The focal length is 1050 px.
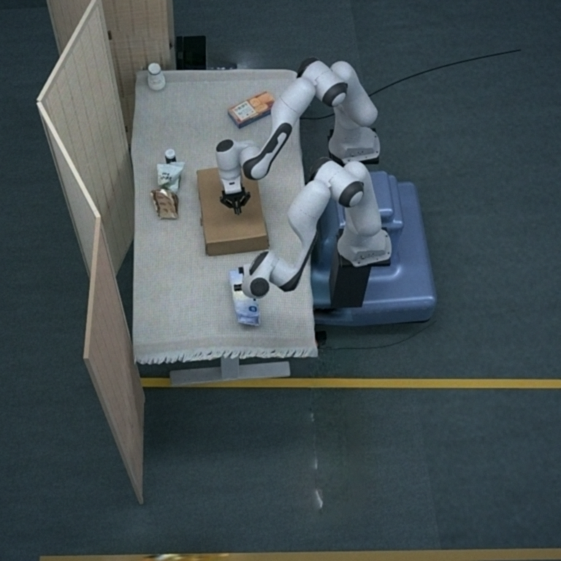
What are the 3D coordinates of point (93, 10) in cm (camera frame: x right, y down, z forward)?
(-66.3, -95.5, 371.1)

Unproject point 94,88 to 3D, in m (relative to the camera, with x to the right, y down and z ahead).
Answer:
(-0.705, -0.730, 3.975)

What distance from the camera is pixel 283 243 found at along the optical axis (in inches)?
172.81

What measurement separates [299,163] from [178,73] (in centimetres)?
72.1

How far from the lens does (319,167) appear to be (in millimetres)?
3753

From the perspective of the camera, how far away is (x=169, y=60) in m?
4.838

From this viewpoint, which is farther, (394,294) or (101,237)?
(394,294)

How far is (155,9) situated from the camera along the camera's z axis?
4.519 metres

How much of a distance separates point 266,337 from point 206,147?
0.937 meters

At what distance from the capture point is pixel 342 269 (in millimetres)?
4395

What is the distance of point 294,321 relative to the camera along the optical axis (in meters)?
4.235

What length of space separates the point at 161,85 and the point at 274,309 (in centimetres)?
119.7

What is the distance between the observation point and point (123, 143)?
4532mm

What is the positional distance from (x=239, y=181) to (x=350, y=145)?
650 mm

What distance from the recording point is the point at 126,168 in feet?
15.410

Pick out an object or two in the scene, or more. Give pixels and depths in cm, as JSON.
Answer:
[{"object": "brown snack bag", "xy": [168, 207], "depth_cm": 441.4}, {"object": "white snack bag", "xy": [169, 170], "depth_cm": 440.6}, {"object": "orange biscuit box", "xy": [249, 115], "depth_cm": 461.8}]

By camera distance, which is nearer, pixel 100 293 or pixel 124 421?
pixel 100 293

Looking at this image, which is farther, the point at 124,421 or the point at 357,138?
the point at 357,138
